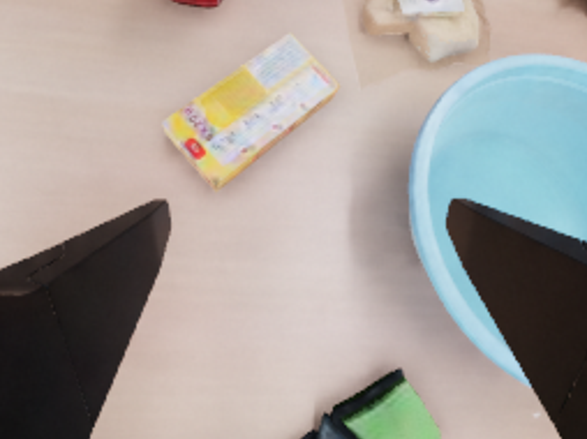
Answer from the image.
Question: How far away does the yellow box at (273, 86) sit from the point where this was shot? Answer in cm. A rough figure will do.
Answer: Roughly 33 centimeters.

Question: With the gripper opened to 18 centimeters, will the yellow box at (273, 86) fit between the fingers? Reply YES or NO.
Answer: YES.

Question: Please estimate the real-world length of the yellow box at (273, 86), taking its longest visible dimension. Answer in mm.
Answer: Roughly 152 millimeters.

